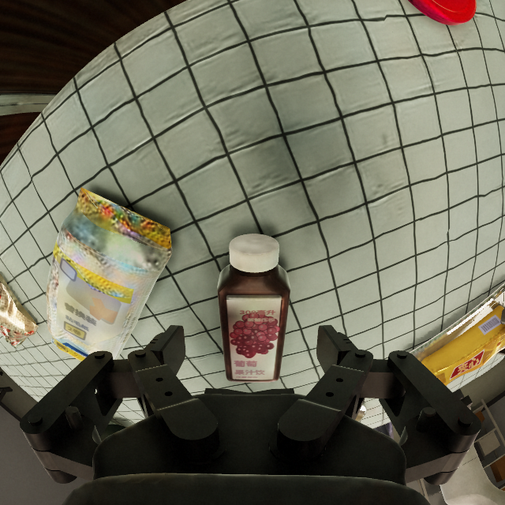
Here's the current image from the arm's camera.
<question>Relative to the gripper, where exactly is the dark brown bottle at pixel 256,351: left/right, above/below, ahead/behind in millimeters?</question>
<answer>right: 4 mm, down: 44 mm, forward: 69 mm</answer>
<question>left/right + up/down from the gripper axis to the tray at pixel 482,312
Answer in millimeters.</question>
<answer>right: 335 mm, down: 46 mm</answer>
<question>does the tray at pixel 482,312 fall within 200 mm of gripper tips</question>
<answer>no</answer>
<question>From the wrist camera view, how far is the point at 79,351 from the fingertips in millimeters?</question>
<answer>approx. 216 mm</answer>
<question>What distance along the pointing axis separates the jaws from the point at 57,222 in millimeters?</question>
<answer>approx. 60 mm</answer>
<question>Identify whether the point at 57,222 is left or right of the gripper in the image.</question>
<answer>left</answer>
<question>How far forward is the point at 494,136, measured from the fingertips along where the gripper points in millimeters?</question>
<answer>approx. 23 mm</answer>
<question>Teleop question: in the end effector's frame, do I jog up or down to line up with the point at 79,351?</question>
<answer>down</answer>
